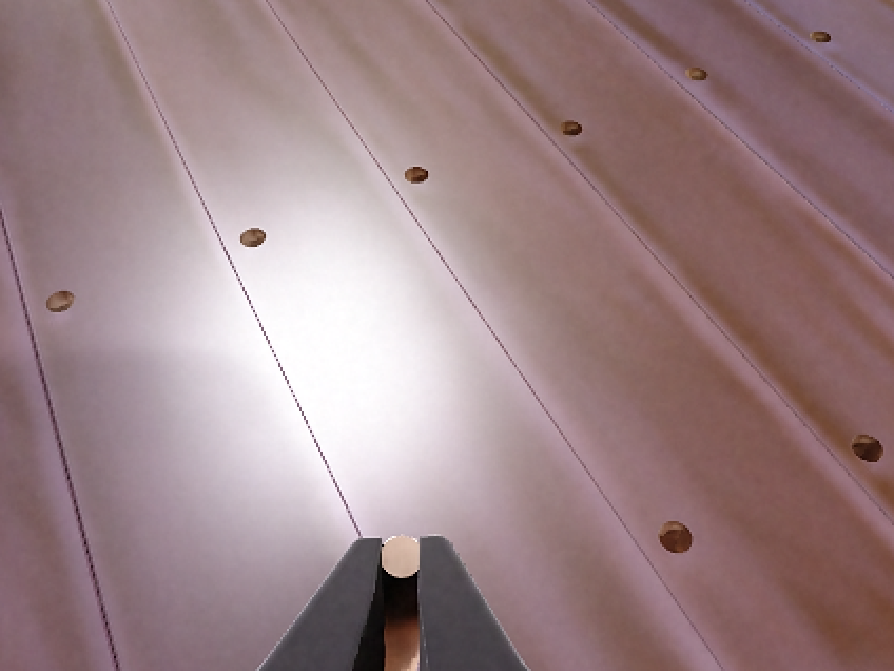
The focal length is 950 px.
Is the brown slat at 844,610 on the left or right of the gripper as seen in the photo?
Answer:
right
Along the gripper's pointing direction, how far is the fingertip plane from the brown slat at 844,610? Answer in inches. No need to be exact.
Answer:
1
